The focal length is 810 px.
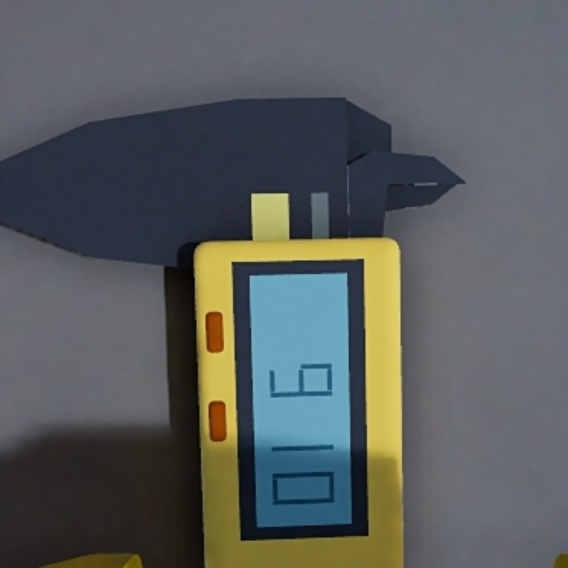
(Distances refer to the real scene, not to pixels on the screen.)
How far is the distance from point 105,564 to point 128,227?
0.056 meters

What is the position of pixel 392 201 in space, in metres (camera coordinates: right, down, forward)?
(0.017, -0.013, 0.124)

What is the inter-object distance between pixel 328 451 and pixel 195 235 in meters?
0.038

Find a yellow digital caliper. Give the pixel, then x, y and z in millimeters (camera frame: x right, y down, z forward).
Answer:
[270,399], at (-2, 17, 117)

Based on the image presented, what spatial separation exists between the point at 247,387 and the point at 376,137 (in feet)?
0.140

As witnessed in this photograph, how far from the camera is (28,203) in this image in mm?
122

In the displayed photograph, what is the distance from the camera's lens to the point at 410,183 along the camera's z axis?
0.402 feet

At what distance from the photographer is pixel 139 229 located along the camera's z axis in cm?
12.2

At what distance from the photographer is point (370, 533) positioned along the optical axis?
0.388ft

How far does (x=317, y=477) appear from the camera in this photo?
0.385 ft

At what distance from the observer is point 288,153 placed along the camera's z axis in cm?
12.2

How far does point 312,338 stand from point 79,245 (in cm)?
3.8

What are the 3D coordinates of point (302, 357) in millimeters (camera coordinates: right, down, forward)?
(3, 11, 117)

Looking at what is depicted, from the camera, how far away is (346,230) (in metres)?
0.123

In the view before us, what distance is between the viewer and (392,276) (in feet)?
0.384
